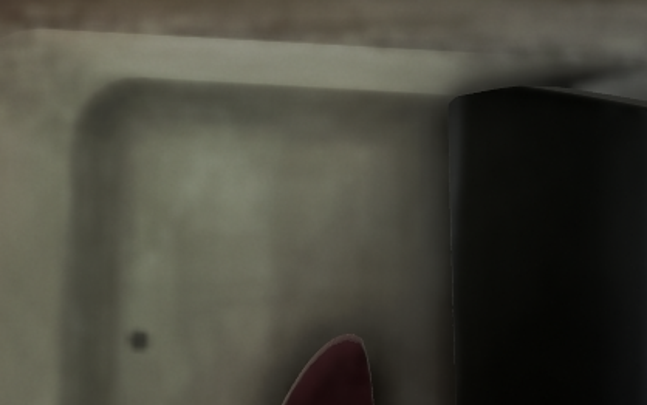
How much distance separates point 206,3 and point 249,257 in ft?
0.186

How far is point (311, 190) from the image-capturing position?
18.8 centimetres

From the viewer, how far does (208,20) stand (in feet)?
0.468

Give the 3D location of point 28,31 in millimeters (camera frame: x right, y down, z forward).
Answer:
(-34, -20, 147)

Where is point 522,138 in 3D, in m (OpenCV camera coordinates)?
(0.026, -0.008, 0.164)

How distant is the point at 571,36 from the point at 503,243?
38mm

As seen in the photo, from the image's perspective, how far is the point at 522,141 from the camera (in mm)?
164

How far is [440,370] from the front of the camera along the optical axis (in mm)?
188

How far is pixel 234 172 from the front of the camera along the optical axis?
0.189m

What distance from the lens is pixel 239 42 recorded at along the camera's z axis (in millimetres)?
146

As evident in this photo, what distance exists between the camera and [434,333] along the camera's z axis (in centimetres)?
18.8

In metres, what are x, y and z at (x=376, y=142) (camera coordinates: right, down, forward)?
(0.008, -0.009, 0.187)

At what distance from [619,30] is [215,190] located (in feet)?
0.237

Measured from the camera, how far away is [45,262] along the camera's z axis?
0.178 m

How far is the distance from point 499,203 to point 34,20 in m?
0.065

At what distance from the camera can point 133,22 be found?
0.471ft
